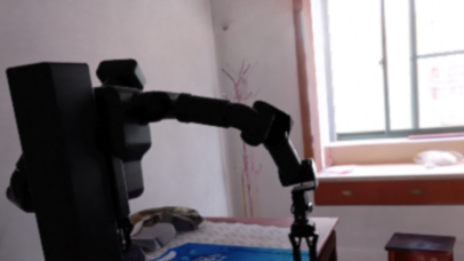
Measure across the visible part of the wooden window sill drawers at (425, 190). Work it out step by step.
Physical size ≈ 18.6 cm
Edges: (425, 178), (426, 204)
Size in the image = sqrt((426 - 425)^2 + (204 - 178)^2) = 26 px
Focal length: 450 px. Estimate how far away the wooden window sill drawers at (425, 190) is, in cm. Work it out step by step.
Depth = focal length * physical size / size in the image = 450 * 18.6 / 26 = 321.9 cm
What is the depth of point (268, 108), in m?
1.366
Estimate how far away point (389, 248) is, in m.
2.758
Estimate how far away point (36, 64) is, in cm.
118.0
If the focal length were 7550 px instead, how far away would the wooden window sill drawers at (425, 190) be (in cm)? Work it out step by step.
Depth = focal length * physical size / size in the image = 7550 * 18.6 / 26 = 5401.2 cm
